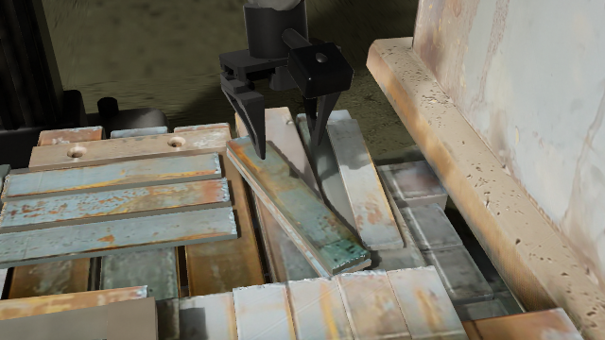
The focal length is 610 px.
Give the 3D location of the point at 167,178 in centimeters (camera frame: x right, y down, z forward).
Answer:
(-14.9, 1.0, 66.8)

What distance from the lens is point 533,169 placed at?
0.631m

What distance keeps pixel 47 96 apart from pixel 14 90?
0.055 metres

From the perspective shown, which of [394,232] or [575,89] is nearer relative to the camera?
[575,89]

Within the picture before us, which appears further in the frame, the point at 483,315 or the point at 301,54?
the point at 483,315

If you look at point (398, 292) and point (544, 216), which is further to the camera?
point (544, 216)

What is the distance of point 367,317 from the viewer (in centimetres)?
44.4

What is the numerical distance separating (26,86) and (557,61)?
2.752 ft

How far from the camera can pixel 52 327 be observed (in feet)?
1.271

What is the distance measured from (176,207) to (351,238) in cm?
18.7

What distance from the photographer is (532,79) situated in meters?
0.616

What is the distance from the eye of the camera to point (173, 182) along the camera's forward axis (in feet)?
2.207

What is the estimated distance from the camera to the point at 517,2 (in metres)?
0.628

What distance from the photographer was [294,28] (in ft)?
1.766

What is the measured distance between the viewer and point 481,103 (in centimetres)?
72.7

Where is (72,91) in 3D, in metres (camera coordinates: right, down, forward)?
(-0.439, -0.151, 1.156)

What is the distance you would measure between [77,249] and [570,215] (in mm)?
471
